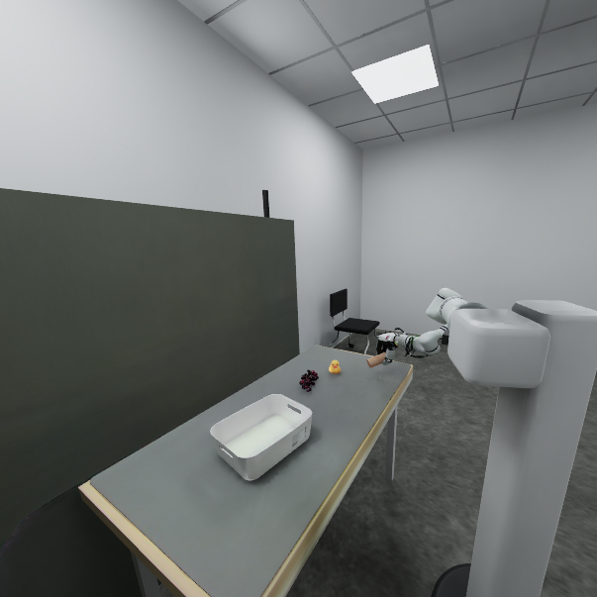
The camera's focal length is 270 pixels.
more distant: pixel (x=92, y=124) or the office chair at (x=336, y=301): The office chair at (x=336, y=301)
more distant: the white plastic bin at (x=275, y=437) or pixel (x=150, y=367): Pixel (x=150, y=367)
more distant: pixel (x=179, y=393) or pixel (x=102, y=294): Pixel (x=179, y=393)
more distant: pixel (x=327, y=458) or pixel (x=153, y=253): Pixel (x=153, y=253)
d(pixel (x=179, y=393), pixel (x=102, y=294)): 506mm
